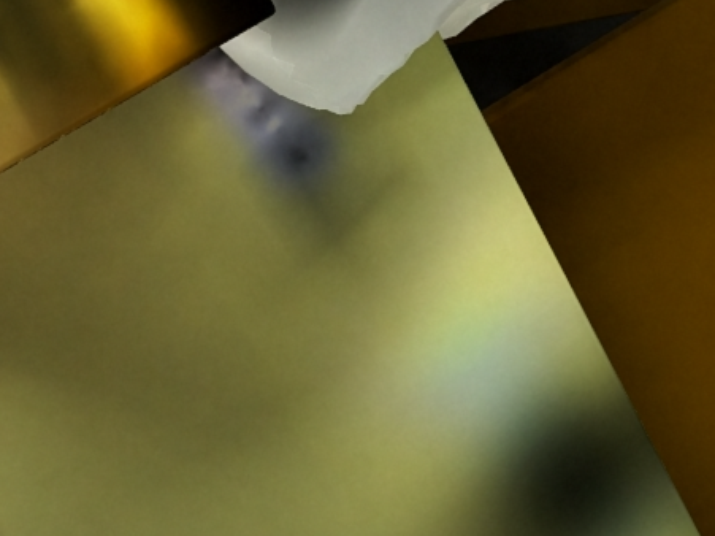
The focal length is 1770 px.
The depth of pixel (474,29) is 172.1 cm.
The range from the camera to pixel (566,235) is 107.1 cm.
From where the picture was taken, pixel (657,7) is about 110.2 cm away.
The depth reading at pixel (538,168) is 106.2 cm.
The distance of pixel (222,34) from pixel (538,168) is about 53.2 cm.
